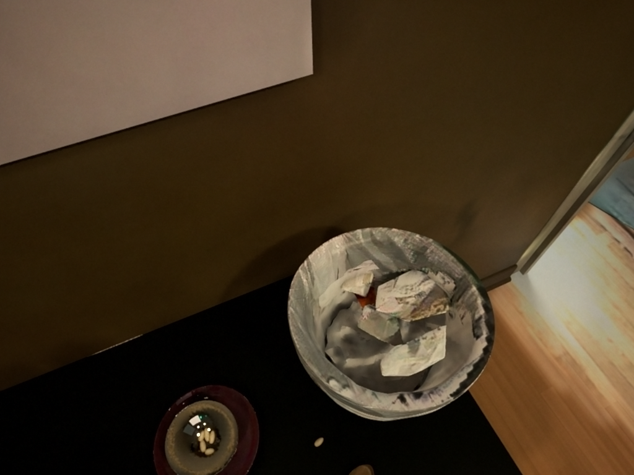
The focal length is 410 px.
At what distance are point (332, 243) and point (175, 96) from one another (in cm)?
31.7

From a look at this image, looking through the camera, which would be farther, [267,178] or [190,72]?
[267,178]

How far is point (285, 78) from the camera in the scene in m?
0.477

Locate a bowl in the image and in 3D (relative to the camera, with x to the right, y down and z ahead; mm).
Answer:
(181, 433), at (-241, 349, 721)

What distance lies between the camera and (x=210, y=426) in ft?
2.447

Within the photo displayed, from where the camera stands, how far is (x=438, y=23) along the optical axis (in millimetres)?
557

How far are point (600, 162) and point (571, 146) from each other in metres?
0.225

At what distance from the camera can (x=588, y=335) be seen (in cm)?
155.8

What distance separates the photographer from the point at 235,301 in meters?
0.897

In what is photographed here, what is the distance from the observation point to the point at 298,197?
0.722 meters

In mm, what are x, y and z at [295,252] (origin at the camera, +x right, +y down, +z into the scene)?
(-45, 31, 860)

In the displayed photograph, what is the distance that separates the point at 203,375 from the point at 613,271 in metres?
1.732

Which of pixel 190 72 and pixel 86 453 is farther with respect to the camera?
pixel 86 453

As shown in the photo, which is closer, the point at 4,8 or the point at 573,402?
the point at 4,8

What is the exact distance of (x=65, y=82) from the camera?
381 mm

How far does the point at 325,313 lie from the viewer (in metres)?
0.698

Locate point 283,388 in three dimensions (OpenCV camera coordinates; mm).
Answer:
(-64, 294, 790)

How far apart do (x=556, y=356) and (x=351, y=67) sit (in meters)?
1.449
